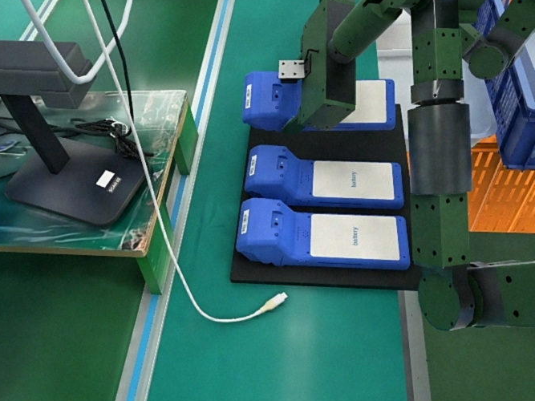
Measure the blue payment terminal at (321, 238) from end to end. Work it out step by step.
Real size ≈ 22.4 cm
Opposite edges: (239, 227), (408, 250)
Size in the image = √((408 - 239)² + (250 - 227)²) = 171 px
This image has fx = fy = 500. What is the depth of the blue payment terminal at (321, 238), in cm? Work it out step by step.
Distance = focal length · real size / size in the image = 500 · 22.4 / 171 = 65.5 cm
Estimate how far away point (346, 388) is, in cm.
58.0
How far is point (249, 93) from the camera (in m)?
0.751
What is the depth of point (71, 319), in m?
0.690
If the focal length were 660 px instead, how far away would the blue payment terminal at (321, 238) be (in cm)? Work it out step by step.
Distance = focal length · real size / size in the image = 660 · 22.4 / 171 = 86.5 cm
